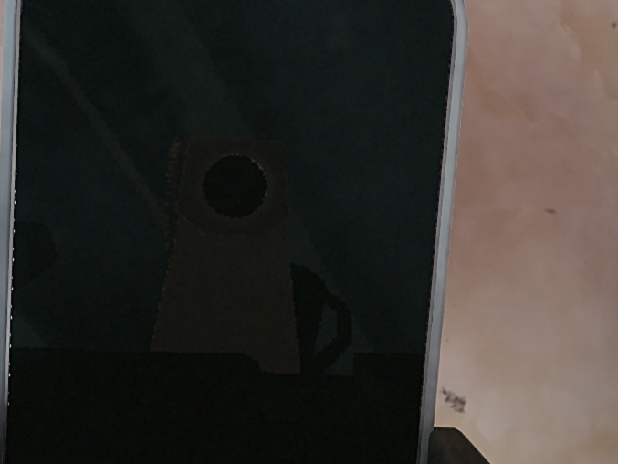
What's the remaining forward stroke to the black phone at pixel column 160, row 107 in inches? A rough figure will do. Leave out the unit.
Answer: 1
